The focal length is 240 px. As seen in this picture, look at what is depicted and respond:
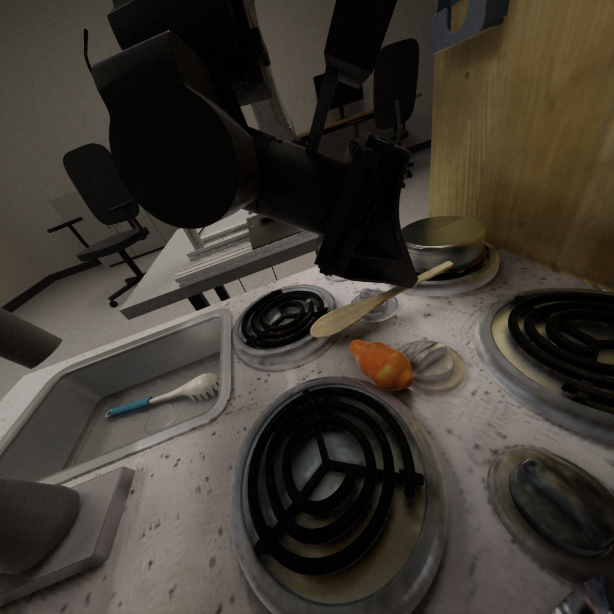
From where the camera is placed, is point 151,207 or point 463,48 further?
point 463,48

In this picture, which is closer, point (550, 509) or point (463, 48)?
point (550, 509)

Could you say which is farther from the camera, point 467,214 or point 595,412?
point 467,214

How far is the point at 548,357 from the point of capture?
159mm

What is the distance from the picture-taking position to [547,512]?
0.11 meters

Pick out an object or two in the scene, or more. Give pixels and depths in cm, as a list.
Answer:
- tap spout [30,353]: 11.9 cm
- stove knob [564,492]: 10.8 cm
- orange vegetable [379,365]: 17.5 cm
- cooking utensil [196,385]: 31.4 cm

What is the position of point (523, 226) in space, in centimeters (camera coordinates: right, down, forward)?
(23.5, -8.7, 25.8)

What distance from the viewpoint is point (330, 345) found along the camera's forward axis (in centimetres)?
24.5

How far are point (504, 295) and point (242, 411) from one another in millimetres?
273

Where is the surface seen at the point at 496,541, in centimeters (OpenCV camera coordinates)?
(9.2, 11.4, 11.6)

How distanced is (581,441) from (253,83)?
28.9 cm

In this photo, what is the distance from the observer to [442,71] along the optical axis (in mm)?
281

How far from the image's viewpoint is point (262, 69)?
15.4cm

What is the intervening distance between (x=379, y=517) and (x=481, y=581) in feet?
0.16

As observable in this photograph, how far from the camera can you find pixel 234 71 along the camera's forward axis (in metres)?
0.15

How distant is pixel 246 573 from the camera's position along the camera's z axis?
0.401 ft

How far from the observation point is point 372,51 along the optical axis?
11.1 cm

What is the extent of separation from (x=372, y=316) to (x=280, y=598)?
20.8 centimetres
